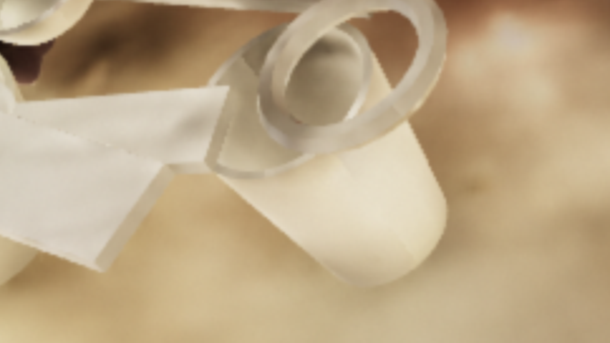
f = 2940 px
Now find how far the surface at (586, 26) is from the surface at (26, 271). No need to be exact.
About 4 in.

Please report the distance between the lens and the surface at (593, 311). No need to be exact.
About 17 in.

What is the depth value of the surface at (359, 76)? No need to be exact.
About 17 in.

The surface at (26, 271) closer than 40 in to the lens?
Yes.

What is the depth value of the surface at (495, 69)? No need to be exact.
About 18 in.

